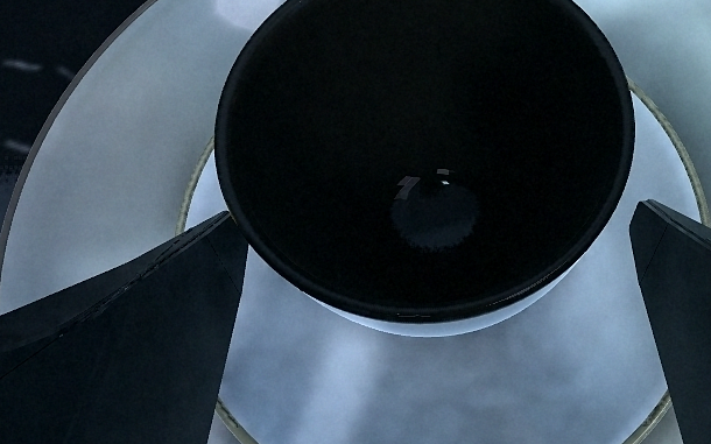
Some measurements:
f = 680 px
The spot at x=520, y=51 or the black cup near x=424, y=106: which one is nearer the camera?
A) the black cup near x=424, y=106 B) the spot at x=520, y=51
B) the spot at x=520, y=51
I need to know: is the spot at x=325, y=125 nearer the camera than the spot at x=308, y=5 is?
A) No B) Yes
A) No
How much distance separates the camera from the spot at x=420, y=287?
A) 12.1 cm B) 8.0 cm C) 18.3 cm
C) 18.3 cm
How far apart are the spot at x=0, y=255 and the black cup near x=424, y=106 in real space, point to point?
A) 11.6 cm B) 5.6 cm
A) 11.6 cm
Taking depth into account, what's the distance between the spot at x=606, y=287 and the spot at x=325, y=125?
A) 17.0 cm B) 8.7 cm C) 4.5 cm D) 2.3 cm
B) 8.7 cm
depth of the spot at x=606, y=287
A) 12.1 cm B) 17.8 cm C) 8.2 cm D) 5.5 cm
B) 17.8 cm
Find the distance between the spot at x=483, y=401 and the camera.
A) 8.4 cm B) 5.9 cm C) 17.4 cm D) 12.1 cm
C) 17.4 cm
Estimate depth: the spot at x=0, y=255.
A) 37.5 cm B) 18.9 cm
B) 18.9 cm
